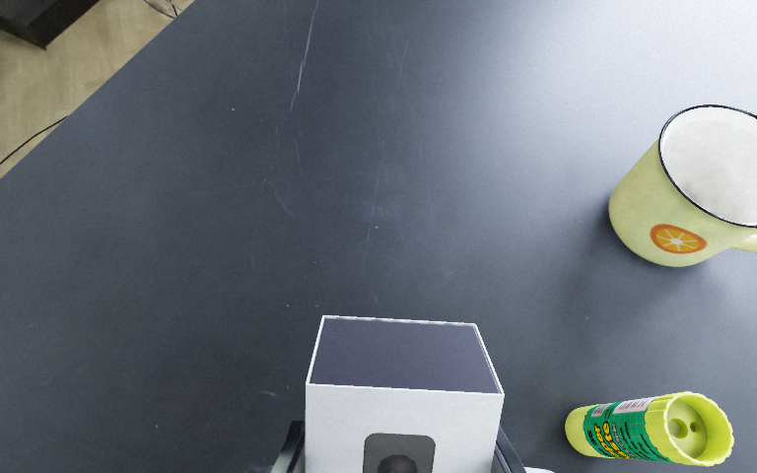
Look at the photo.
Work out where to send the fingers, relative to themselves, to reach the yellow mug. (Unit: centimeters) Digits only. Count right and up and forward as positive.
(25.1, 11.5, 18.9)
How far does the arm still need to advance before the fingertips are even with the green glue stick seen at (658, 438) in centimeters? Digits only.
2.0
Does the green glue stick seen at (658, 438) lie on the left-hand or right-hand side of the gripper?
right
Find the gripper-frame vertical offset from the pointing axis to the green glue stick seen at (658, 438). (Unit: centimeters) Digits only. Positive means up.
-1.1
